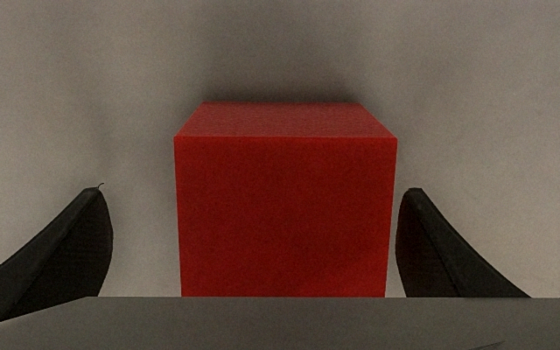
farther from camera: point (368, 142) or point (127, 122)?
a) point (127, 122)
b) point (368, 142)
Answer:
a) point (127, 122)
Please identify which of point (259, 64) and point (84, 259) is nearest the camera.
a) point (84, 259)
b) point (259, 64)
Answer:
a) point (84, 259)
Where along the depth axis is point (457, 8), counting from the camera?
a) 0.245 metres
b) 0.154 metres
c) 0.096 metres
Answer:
b) 0.154 metres
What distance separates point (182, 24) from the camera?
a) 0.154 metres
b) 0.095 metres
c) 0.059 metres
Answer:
a) 0.154 metres
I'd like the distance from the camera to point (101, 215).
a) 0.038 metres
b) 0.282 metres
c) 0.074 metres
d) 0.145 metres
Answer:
d) 0.145 metres
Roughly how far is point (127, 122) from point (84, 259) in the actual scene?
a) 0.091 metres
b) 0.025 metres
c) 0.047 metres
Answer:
c) 0.047 metres
